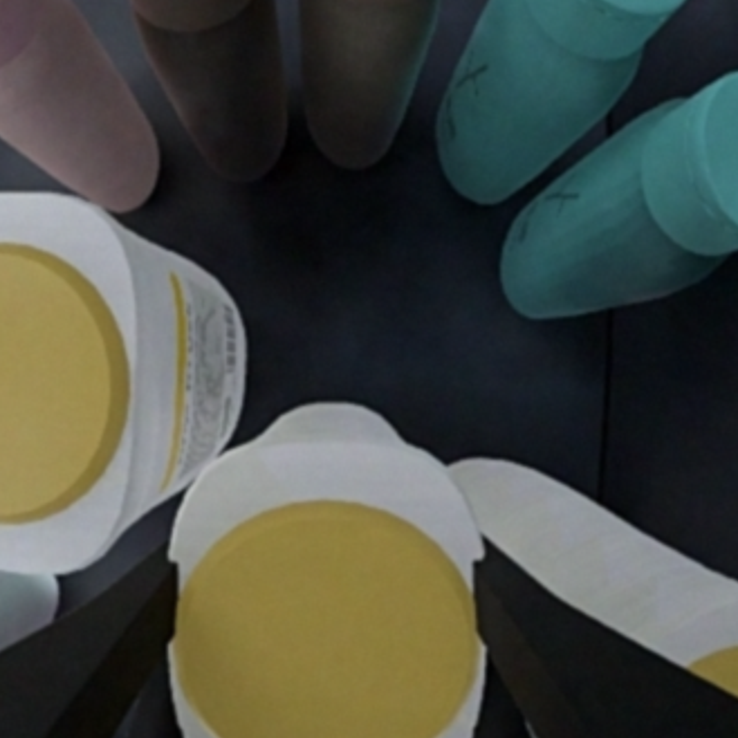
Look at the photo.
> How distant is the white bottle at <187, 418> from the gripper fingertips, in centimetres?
5.1 centimetres
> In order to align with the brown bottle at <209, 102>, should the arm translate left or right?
left
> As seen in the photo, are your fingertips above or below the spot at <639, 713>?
above
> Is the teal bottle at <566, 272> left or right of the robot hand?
right
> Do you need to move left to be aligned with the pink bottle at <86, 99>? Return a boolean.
true
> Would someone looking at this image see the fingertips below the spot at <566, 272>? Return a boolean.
true
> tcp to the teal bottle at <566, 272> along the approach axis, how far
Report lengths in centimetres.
12.3 centimetres
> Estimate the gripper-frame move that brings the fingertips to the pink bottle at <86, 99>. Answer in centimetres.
left by 7.3 centimetres; up by 6.5 centimetres; forward by 12.0 centimetres
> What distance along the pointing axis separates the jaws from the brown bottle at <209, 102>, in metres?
0.124 metres
